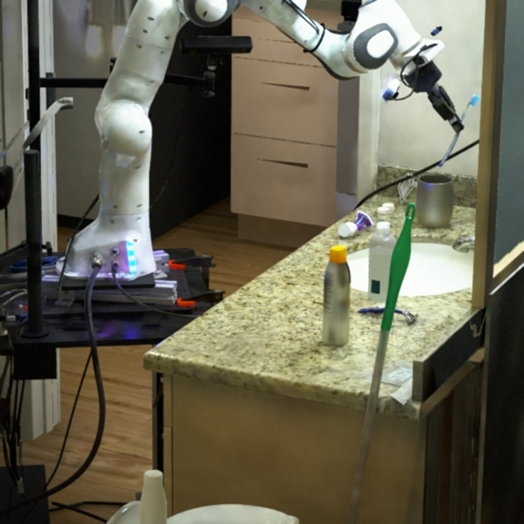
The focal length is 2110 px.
To pick up the metal cup seen at (439, 205), how wide is it across?
A) 0.04m
B) 0.09m
Answer:
B
To pick up the silver spray can seen at (334, 280), how wide is it across?
A) 0.05m
B) 0.10m
Answer:
A
What would a ruler say the silver spray can seen at (334, 280) is, lengthwise?
A) 0.17m
B) 0.07m
C) 0.10m
D) 0.26m
Answer:
A
Which is the more distant of the silver spray can seen at (334, 280) and the metal cup seen at (439, 205)?
A) the silver spray can
B) the metal cup
Answer:
B
